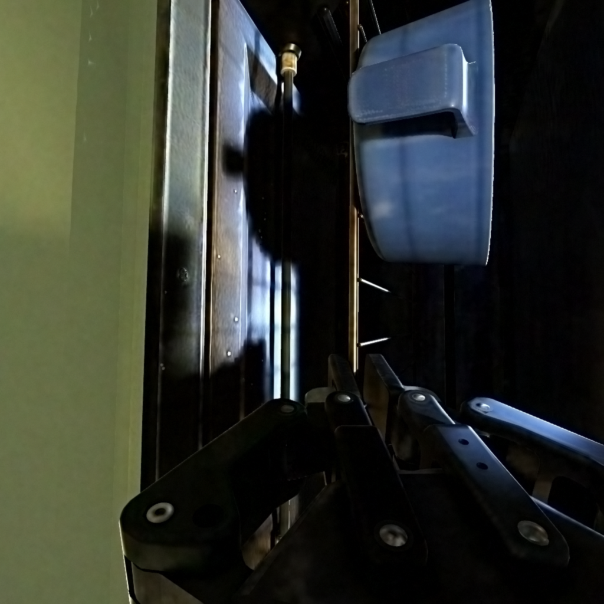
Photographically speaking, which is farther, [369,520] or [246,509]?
[246,509]

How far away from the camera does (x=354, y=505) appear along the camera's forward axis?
0.077m

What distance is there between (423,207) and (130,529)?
13.2 centimetres

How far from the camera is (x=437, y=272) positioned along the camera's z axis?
41.4 cm

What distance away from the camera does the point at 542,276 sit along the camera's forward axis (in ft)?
0.841

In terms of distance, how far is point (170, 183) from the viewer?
16.5 centimetres

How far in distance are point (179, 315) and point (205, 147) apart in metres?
0.084

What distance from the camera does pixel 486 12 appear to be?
131mm

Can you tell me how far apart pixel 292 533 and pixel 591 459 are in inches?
3.04

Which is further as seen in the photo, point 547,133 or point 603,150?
point 547,133

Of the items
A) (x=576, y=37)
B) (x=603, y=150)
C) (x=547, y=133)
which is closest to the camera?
(x=603, y=150)

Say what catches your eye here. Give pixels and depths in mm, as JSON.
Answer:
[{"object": "blue container", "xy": [450, 82], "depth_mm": 113}]

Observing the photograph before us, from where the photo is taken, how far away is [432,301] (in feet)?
1.360

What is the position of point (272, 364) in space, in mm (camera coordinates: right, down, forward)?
(-20, 42, 264)

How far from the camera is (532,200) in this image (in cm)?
28.2

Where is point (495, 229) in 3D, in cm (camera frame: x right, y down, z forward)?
(19.2, -7.2, 39.2)

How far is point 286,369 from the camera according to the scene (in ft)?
0.804

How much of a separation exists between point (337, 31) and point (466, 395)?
0.335 m
